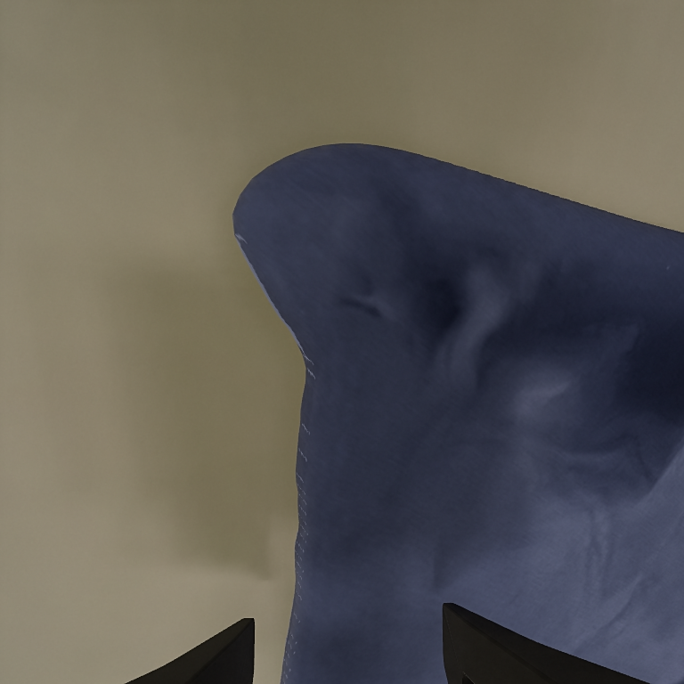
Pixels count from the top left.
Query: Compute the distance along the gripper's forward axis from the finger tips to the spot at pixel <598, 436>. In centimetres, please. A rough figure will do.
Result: 1
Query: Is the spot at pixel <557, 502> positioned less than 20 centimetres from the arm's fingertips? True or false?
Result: True.
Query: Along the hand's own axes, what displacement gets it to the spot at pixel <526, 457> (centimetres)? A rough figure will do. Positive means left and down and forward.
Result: -5, -4, 1
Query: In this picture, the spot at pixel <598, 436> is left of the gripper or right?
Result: right
